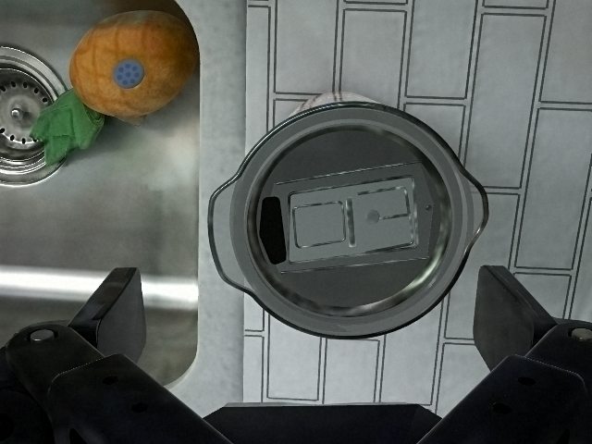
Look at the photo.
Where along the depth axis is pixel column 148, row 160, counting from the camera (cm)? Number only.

52.2

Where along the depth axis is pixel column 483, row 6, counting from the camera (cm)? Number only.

33.0

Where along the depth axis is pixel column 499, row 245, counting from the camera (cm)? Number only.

37.0

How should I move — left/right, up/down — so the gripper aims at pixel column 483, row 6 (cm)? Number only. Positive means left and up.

[-9.7, +8.1]

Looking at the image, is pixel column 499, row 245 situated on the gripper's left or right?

right

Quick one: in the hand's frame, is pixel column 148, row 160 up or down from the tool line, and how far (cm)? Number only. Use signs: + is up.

-3.4

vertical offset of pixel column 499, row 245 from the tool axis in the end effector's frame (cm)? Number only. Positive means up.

-5.4

